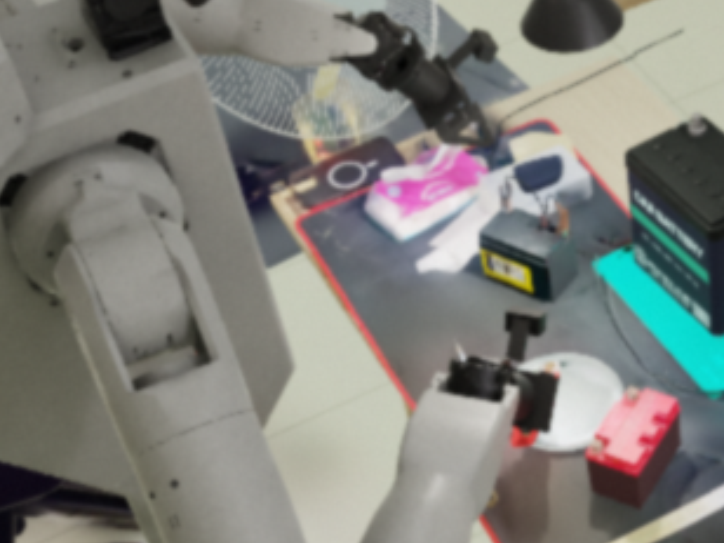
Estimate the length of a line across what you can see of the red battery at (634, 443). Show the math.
Actual size ≈ 14.1 cm
Edges: (602, 495), (665, 395)
Size in the image = √((665 − 602)² + (495 − 395)²) = 118 px
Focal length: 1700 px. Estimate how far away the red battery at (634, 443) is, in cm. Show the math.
Depth = focal length × actual size ÷ size in the image = 1700 × 14.1 ÷ 118 = 203.1 cm
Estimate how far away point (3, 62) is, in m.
1.457
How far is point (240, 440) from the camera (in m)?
1.461
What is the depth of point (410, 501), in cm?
164.4
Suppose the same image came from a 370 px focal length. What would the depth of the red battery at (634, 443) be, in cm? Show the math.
Depth = focal length × actual size ÷ size in the image = 370 × 14.1 ÷ 118 = 44.2 cm
